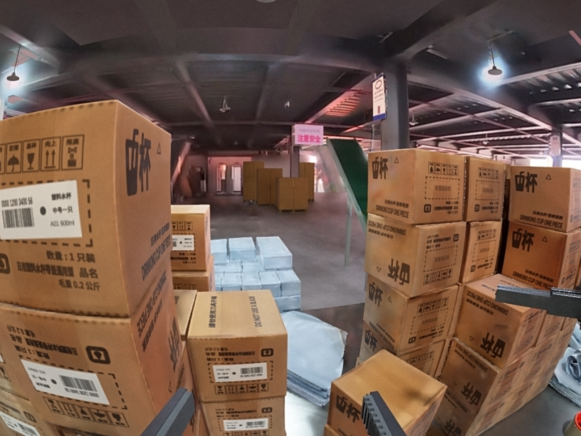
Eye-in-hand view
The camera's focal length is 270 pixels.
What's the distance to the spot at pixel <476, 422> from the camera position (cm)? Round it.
37 centimeters

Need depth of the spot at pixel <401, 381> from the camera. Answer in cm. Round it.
36 centimeters

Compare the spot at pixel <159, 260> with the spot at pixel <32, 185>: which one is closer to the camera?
the spot at pixel <32, 185>

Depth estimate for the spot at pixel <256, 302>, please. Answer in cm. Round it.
42 centimeters

